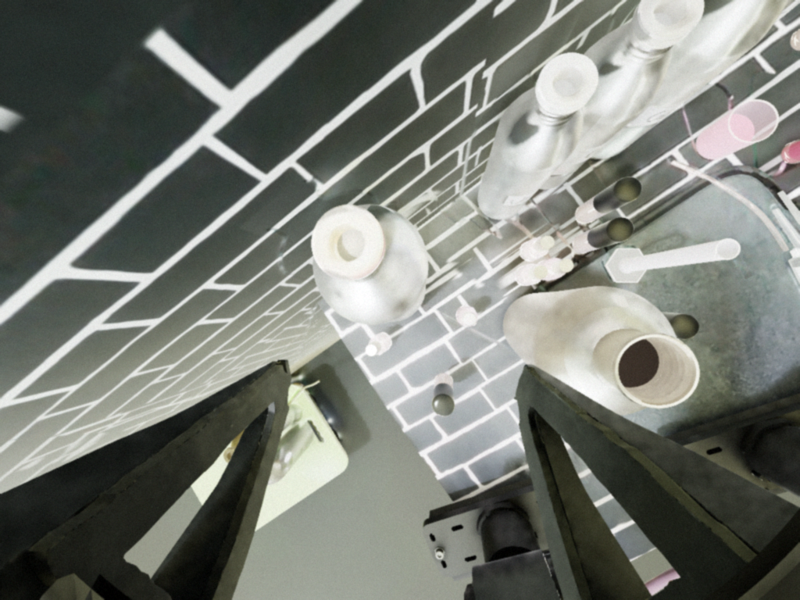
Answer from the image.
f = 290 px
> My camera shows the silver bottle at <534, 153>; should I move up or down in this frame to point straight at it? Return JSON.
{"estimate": "up"}
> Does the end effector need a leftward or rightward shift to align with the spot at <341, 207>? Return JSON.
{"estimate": "left"}
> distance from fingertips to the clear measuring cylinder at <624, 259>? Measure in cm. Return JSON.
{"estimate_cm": 38.2}
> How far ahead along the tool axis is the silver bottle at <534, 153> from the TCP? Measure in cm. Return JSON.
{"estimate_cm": 17.0}
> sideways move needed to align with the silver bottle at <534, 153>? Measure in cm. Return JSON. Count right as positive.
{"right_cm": 9.6}
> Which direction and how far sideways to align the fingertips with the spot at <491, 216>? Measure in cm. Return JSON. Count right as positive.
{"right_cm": 11.2}
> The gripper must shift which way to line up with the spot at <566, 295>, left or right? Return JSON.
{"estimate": "right"}
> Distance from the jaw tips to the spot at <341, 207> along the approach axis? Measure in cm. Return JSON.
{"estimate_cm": 8.4}
